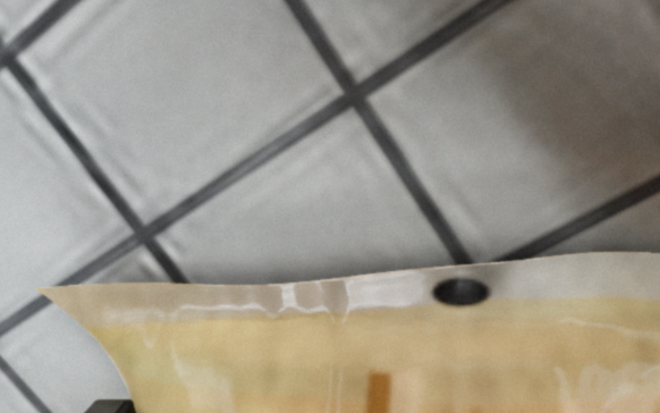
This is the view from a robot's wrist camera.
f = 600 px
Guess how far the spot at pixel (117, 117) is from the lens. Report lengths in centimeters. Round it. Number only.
11
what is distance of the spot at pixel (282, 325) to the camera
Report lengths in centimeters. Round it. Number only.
10
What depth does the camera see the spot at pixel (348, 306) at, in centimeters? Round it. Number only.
9
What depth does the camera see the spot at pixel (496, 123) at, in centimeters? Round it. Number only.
10
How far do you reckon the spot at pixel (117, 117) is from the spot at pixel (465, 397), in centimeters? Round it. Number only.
7
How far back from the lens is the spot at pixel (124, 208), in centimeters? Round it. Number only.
11
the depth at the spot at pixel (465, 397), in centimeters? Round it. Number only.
9
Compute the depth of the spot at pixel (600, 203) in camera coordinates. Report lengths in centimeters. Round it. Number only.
10
